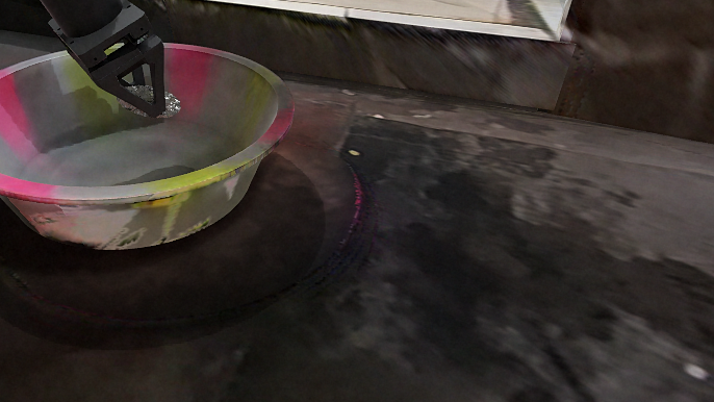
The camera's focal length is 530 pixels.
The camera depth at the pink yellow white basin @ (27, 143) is 512 mm.
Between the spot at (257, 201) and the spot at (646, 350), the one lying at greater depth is the spot at (257, 201).
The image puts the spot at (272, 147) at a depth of 439 mm.
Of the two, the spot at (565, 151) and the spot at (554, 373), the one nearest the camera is the spot at (554, 373).
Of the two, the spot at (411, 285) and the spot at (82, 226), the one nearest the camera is the spot at (82, 226).
